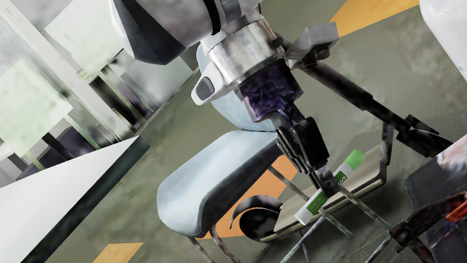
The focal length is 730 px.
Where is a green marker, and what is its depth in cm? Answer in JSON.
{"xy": [316, 202], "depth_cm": 90.4}
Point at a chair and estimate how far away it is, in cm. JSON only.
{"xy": [209, 201], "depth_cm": 197.3}
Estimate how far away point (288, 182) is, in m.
2.554
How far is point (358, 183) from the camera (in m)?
2.680
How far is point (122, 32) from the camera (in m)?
0.781
